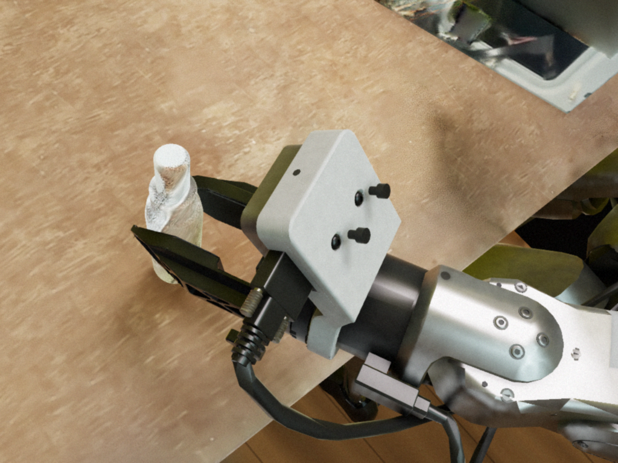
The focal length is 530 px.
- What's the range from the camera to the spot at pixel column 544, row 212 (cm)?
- ~73.7 centimetres
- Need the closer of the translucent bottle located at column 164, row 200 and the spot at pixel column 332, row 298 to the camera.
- the spot at pixel column 332, row 298
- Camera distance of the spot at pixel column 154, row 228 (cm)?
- ~25.3 centimetres
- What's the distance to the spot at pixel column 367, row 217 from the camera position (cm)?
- ~19.7 centimetres
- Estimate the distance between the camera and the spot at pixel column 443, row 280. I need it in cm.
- ~21.6 centimetres
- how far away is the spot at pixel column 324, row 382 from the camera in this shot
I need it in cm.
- ~106.5 centimetres
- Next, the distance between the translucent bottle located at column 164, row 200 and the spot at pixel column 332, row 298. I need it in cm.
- ~9.4 centimetres
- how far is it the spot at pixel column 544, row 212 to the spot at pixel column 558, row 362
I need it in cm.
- ~58.6 centimetres
